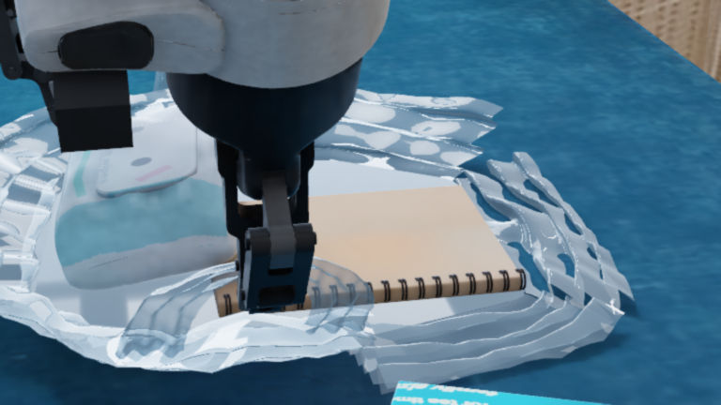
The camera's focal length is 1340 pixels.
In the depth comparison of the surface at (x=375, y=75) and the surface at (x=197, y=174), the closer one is the surface at (x=197, y=174).
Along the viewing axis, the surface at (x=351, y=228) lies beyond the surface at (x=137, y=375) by 14.6 centimeters.
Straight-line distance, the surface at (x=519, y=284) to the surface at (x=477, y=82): 40.6 centimeters.
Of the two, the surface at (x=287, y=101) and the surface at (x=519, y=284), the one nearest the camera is the surface at (x=287, y=101).
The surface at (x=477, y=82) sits 120.9 centimeters from the camera.
